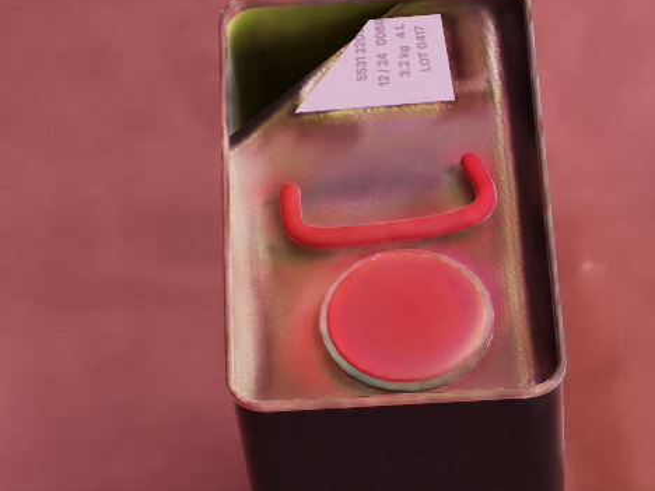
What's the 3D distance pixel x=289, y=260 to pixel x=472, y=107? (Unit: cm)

8 centimeters

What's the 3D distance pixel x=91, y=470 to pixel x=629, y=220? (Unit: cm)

24 centimeters

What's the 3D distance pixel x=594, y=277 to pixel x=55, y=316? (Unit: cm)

21 centimeters

